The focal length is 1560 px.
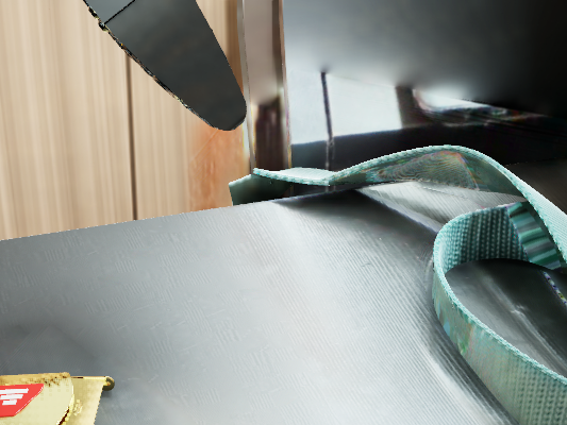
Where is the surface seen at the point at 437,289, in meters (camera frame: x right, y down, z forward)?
(0.062, 0.031, 0.630)

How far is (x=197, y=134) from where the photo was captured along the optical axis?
73.8cm

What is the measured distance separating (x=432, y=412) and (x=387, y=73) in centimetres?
21.2

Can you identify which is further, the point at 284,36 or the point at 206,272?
the point at 284,36

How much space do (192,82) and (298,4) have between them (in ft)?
0.784

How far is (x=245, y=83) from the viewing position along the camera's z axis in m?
0.727

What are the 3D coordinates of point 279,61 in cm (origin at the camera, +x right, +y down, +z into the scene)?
(-0.2, -7.0, 72.1)

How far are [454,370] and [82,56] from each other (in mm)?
227

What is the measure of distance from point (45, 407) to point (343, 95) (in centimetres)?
24.0

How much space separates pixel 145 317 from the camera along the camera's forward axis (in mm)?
631

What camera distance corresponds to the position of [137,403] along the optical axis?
58.0 centimetres

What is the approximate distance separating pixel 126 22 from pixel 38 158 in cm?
27.0

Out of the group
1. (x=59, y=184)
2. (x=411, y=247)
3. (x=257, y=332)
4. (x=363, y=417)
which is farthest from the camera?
(x=59, y=184)

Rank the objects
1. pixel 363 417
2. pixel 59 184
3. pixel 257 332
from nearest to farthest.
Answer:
pixel 363 417
pixel 257 332
pixel 59 184

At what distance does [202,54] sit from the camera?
47.0cm

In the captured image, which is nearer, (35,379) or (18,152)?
(35,379)

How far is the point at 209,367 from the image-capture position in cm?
60.1

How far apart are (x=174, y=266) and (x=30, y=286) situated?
0.062 meters

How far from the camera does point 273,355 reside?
1.995ft

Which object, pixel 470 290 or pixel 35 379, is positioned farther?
pixel 470 290

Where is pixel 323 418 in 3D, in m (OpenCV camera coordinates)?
(0.015, 0.076, 0.573)

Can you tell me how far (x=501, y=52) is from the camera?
0.750m

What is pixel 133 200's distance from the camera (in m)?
0.744
